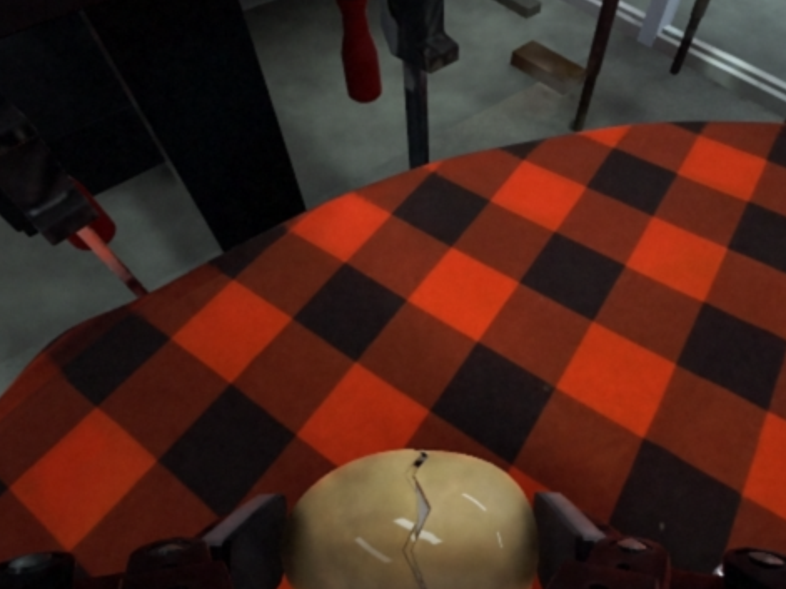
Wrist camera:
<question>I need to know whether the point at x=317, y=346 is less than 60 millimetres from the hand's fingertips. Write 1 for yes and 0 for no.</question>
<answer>0</answer>
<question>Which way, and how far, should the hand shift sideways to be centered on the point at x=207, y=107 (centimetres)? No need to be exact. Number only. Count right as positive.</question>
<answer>-14</answer>
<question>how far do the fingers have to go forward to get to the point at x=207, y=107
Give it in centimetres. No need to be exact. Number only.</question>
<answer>16</answer>
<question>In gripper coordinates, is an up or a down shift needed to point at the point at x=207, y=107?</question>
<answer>up</answer>
